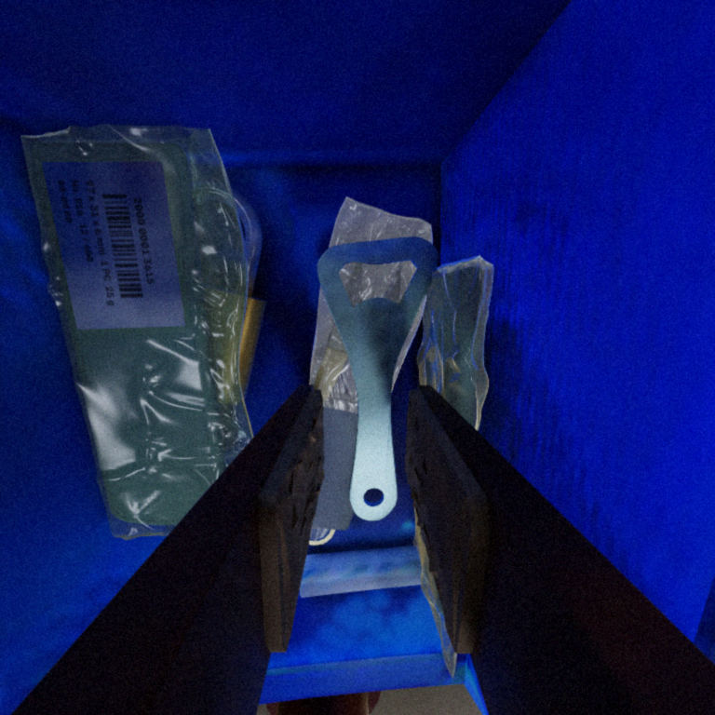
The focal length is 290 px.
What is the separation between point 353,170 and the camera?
8.4cm

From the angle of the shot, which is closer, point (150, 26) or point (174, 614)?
point (174, 614)

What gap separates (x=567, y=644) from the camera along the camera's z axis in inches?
0.76

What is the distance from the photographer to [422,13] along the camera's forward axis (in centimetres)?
4.0

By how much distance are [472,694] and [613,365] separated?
11.4cm

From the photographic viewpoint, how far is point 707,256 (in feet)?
0.09

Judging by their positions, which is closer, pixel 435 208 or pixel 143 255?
pixel 143 255

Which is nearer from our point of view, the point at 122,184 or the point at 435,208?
the point at 122,184

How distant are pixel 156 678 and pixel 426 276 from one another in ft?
0.27

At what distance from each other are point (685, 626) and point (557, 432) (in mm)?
23

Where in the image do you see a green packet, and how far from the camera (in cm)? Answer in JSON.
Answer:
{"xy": [180, 247], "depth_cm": 6.7}

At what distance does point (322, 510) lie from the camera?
9.5 centimetres

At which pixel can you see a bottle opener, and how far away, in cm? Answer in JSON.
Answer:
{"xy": [367, 351], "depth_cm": 8.4}

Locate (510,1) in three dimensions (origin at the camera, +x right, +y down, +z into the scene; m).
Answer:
(0.021, -0.048, 0.039)

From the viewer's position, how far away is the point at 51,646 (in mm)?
62

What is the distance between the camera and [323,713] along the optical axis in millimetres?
281

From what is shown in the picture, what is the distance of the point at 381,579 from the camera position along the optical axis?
98mm

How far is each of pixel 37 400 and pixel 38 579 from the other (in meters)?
0.04

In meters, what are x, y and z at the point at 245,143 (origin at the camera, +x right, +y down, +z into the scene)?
(-0.028, -0.052, 0.070)
